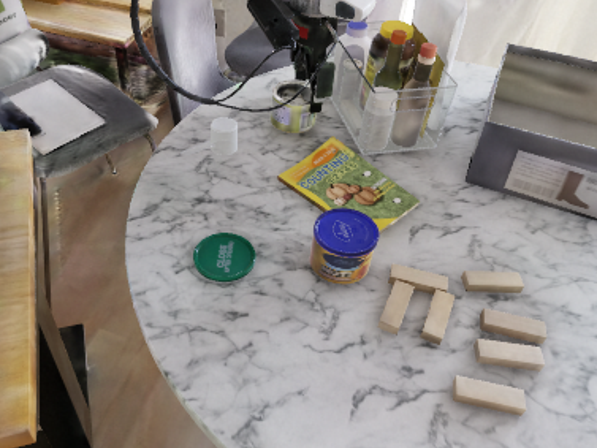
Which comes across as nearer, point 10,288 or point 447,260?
point 10,288

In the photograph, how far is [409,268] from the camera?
2.439 ft

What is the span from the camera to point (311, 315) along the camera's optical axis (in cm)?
68.9

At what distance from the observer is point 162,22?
1.193m

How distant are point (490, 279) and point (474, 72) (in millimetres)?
628

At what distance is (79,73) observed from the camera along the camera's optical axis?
1.619 metres

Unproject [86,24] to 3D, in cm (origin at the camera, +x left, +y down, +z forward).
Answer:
(76.2, -71.6, 189.5)

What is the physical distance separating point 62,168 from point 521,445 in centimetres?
114.8

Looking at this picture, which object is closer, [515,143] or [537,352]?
[537,352]

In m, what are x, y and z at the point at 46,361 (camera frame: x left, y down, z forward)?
(0.433, 0.237, 0.895)

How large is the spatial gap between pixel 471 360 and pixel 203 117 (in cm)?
62.1

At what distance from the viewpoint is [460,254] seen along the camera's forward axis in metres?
0.794

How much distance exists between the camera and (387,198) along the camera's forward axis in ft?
2.800

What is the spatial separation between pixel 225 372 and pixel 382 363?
0.613 ft

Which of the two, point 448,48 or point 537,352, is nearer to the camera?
point 537,352

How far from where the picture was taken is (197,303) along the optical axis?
68.5 centimetres

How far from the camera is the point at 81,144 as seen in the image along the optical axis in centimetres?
138.5
